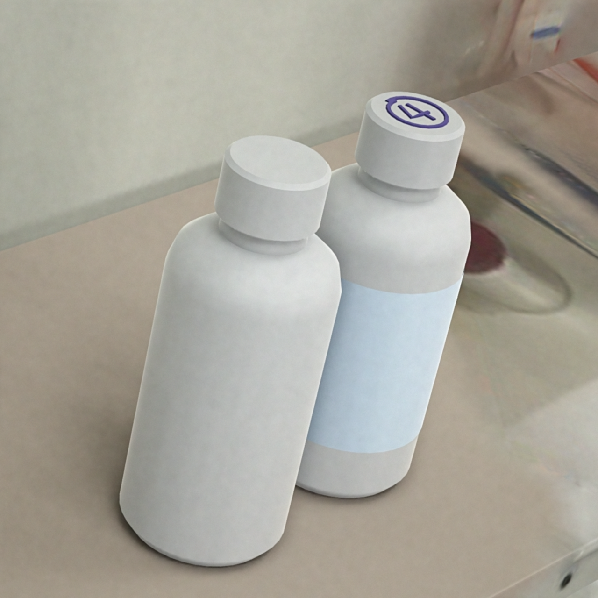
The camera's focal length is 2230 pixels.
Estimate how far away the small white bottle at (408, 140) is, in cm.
59.0
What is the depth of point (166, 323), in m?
0.562
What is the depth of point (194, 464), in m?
0.571
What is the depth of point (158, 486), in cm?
58.0
